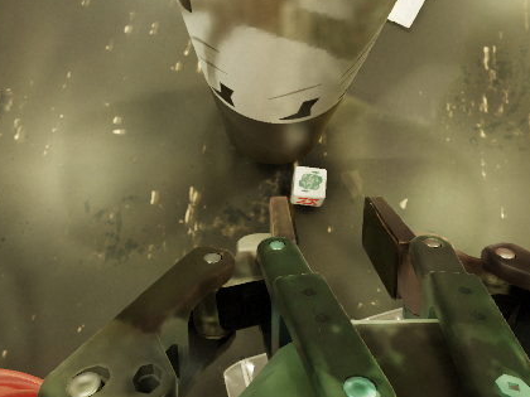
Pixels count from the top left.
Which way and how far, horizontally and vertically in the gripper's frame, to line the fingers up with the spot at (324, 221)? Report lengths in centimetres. right 1.0 centimetres, down 2.6 centimetres
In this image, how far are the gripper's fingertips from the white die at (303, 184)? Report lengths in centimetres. roughly 5.0 centimetres
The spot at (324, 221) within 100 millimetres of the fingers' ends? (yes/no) yes
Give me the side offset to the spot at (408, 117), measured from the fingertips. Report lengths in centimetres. right 6.4 centimetres
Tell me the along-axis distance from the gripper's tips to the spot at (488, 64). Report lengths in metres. roughly 0.113 metres
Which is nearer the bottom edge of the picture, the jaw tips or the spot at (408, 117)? the jaw tips
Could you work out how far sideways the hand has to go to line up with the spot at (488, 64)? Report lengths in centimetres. right 12.0 centimetres
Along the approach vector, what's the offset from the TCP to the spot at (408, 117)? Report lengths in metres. roughly 0.091 metres
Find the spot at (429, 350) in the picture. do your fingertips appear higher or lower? higher
